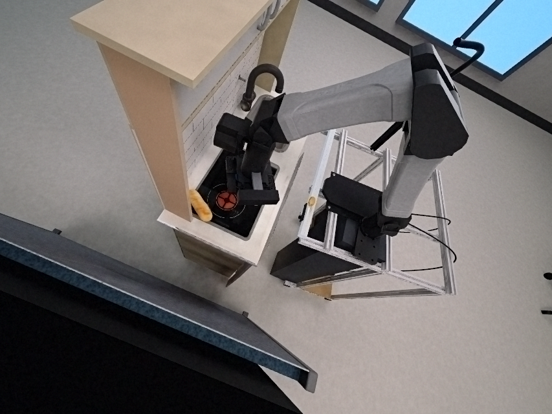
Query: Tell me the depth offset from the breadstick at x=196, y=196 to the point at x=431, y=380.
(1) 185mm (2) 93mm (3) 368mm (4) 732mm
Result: 4
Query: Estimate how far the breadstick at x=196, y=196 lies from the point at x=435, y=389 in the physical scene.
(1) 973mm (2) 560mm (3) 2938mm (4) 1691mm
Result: 4
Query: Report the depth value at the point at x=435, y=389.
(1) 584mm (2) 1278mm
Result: 2
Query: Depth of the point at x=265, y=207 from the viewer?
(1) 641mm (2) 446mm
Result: 1
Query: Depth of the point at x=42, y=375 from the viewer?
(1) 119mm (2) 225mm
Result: 2
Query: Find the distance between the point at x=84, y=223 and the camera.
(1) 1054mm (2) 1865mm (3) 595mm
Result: 1
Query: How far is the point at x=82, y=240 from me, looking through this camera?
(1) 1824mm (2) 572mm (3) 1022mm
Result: 3
